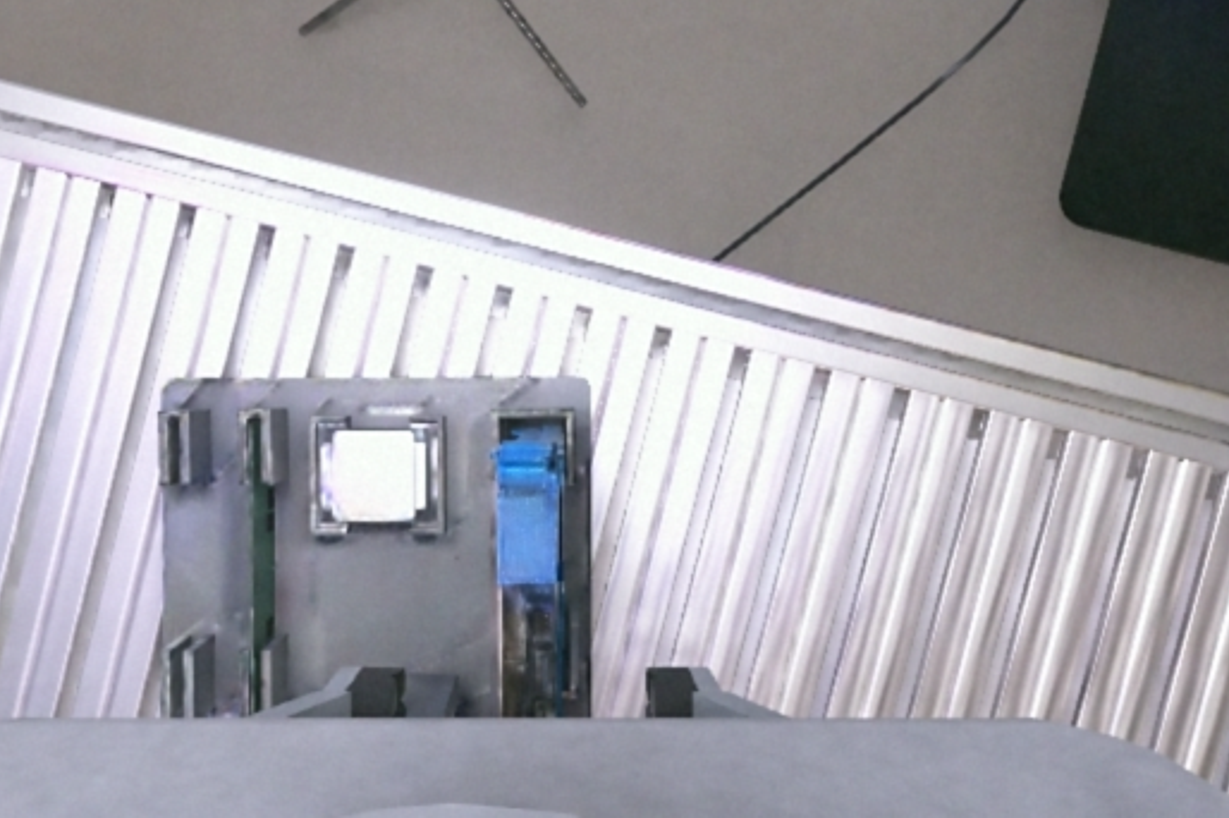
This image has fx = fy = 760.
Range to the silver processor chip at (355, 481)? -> Around 35.4 centimetres.
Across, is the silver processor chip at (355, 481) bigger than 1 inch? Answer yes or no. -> yes
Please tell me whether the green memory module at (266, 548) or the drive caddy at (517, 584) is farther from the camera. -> Farther: the green memory module
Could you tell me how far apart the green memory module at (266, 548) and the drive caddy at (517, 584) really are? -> Best guess: 18.5 centimetres.
